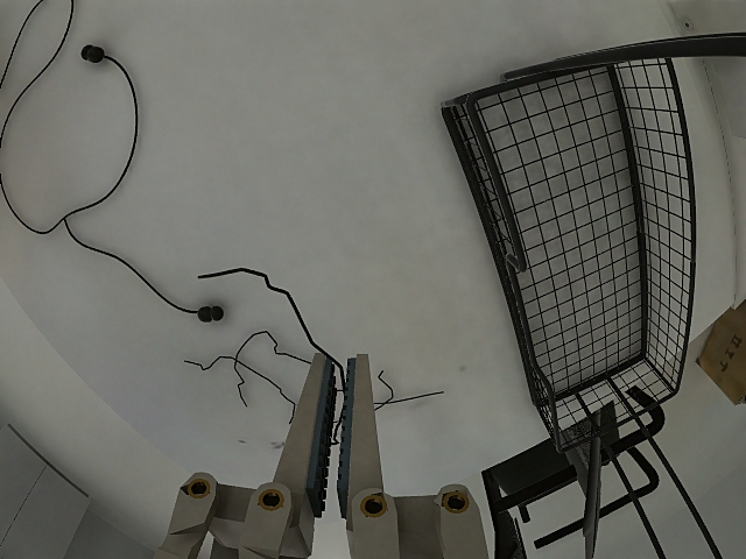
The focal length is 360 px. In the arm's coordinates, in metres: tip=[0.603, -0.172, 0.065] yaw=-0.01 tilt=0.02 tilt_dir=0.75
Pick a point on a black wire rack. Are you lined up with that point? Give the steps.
Black wire rack: pixel (548, 70)
Where the gripper would land: (351, 270)
Error right in the image: about 0.082 m
Error up in the image: about 0.116 m
Image right, in the arm's axes = (cos(yaw), sin(yaw)) = (cos(-0.01), sin(-0.01)) = (1.000, -0.010)
Image up, in the arm's axes = (-sin(yaw), cos(yaw)) = (0.010, 1.000)
Move = error right * image right + error up * image up = 0.082 * (1.000, -0.010) + 0.116 * (0.010, 1.000) = (0.083, 0.115) m
New position = tip + move = (0.603, -0.172) + (0.083, 0.115) = (0.686, -0.057) m
Length of the move = sqrt(0.083^2 + 0.115^2) = 0.142 m
Lined up (within 0.02 m)? 0.142 >= 0.02, so no
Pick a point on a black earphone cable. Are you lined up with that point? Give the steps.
Black earphone cable: pixel (98, 56)
Where the gripper would land: (351, 270)
Error right in the image: about -0.155 m
Error up in the image: about 0.150 m
Image right, in the arm's axes = (cos(yaw), sin(yaw)) = (cos(-0.01), sin(-0.01)) = (1.000, -0.010)
Image up, in the arm's axes = (-sin(yaw), cos(yaw)) = (0.010, 1.000)
Move = error right * image right + error up * image up = -0.155 * (1.000, -0.010) + 0.150 * (0.010, 1.000) = (-0.153, 0.152) m
New position = tip + move = (0.603, -0.172) + (-0.153, 0.152) = (0.450, -0.020) m
Length of the move = sqrt((-0.153)^2 + 0.152^2) = 0.216 m
Lined up (within 0.02 m)? 0.216 >= 0.02, so no
